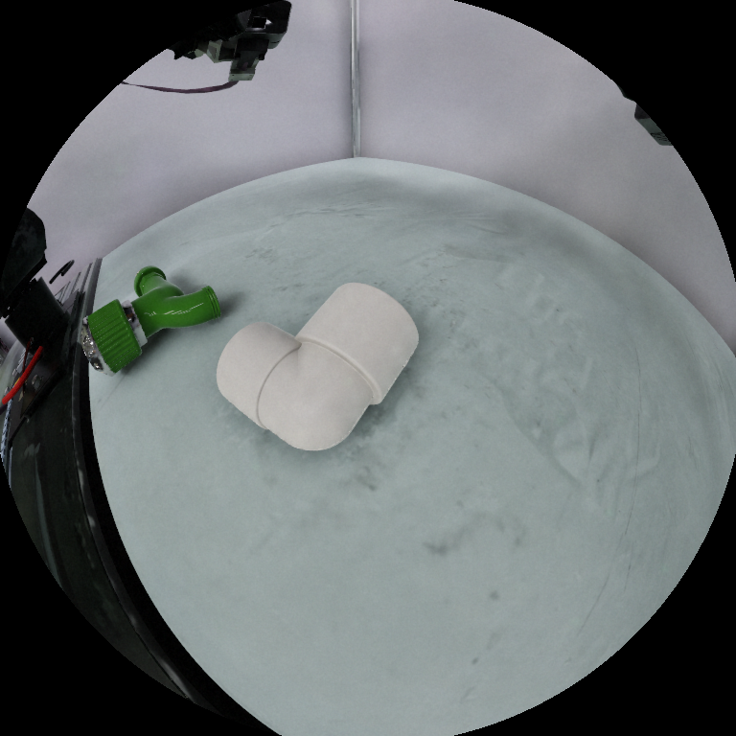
Question: how far the spot at (471, 291) from the green water faucet at pixel (100, 342)
Answer: 212 millimetres.

Question: How far off is the green water faucet at pixel (100, 342) from whoever took this picture?
Answer: 81 millimetres.

Question: Camera distance of the white pipe fitting at pixel (345, 334)?
Answer: 71 millimetres.

Question: Is distance camera to the spot at (471, 291) smaller than 100 millimetres?
Answer: No.

Question: What is the distance between the white pipe fitting at pixel (345, 334) and the spot at (628, 310), measured point to point?
Answer: 264 millimetres.

